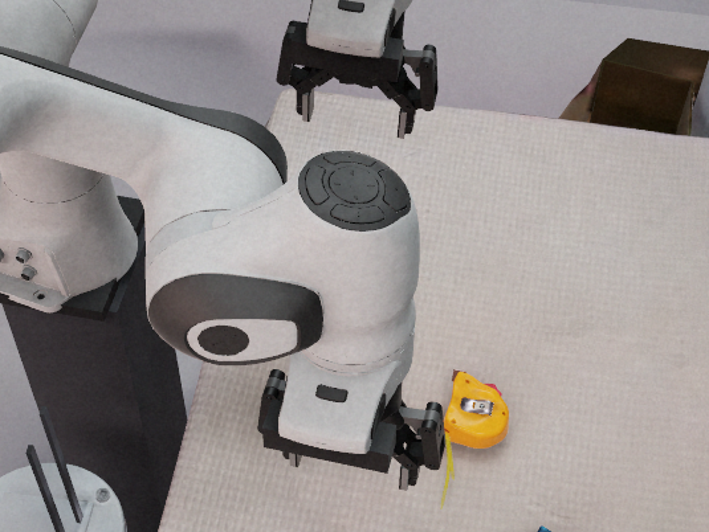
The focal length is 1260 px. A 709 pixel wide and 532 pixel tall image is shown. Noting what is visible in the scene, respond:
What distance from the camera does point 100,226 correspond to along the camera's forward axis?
139.0 centimetres

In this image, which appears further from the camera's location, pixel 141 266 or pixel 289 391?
pixel 141 266

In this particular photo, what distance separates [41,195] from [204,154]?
534 millimetres

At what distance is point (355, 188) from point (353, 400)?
15.6 centimetres

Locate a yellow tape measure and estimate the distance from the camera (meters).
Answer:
(484, 429), 1.299 meters

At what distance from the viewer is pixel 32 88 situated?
0.770 m

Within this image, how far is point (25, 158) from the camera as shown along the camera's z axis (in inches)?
50.17

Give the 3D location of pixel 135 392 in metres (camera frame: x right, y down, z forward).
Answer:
(-0.270, 0.157, 1.566)

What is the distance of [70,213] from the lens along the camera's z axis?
135.0 cm

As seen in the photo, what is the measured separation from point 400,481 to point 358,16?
14.84 inches

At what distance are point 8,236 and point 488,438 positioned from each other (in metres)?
0.560

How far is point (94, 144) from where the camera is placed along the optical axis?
827 mm

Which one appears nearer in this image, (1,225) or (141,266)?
(1,225)

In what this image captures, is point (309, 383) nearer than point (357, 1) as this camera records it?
Yes

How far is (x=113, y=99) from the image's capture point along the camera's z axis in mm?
817

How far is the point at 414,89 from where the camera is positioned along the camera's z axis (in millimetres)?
1177

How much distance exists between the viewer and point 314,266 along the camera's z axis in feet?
2.555

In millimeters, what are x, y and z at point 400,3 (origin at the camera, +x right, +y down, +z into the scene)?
(39, -217, 1051)
